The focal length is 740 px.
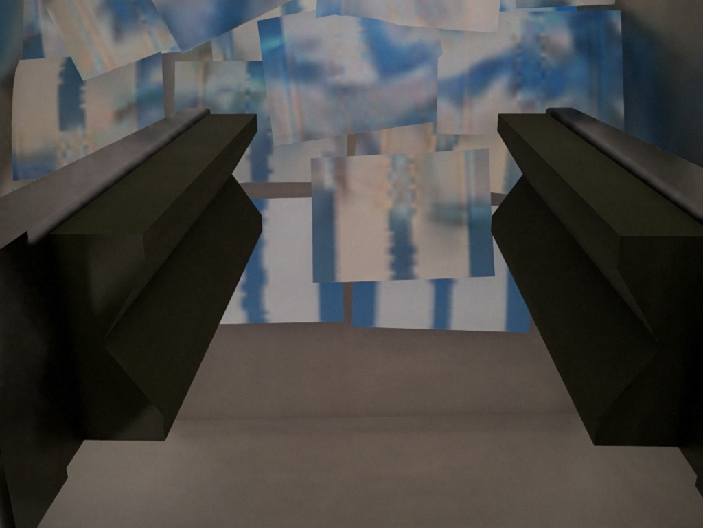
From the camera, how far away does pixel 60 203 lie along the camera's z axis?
2.52 inches

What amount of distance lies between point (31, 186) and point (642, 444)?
0.060 m

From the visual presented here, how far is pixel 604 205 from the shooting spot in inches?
2.58

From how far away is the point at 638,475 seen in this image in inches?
4.14

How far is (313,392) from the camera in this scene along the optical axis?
0.434 feet

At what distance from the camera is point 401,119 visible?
4.97 inches

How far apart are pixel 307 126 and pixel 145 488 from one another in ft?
0.208

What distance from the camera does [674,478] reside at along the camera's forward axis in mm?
100

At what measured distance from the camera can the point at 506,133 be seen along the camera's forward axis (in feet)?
0.353

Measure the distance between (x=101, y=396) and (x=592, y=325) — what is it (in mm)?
46

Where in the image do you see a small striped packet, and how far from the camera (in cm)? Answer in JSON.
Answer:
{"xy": [382, 221], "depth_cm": 12.5}

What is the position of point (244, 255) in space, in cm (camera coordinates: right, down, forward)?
(-1.5, -0.1, 10.5)

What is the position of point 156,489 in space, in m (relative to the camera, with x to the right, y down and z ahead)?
(-0.027, 0.031, 0.101)

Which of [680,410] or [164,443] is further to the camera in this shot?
[164,443]

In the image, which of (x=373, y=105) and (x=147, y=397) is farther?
(x=373, y=105)

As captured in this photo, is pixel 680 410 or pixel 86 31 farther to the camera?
pixel 86 31

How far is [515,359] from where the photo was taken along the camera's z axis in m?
0.132
